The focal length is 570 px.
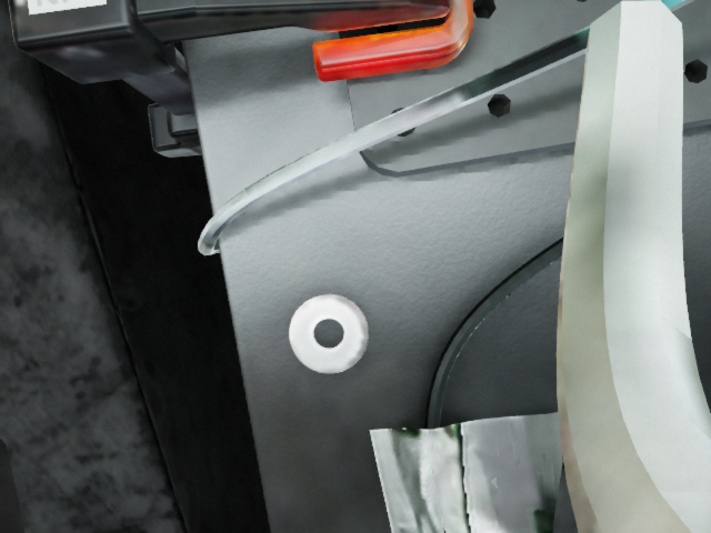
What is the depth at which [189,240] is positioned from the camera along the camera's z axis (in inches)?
11.19

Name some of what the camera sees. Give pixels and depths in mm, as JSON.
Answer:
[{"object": "washer", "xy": [352, 345], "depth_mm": 162}]

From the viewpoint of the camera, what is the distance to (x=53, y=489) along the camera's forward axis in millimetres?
189

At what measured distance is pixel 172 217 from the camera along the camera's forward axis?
0.27m

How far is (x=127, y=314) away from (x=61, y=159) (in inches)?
2.15

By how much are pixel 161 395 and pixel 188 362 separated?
0.04 m

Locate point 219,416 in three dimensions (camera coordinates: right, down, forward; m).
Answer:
(-0.060, 0.066, 0.254)

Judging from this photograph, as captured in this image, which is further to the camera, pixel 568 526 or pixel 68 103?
pixel 68 103

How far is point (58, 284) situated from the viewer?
0.613 ft

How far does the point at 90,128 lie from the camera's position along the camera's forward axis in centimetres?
20.9

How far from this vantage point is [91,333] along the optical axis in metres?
0.19

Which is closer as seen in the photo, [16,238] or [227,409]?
[16,238]

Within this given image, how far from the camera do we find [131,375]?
0.19m

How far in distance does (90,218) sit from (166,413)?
0.07 metres

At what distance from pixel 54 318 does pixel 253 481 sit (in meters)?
0.13

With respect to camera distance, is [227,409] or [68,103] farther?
[227,409]

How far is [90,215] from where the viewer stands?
0.620 feet

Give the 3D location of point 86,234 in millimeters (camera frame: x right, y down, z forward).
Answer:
(-87, -10, 186)
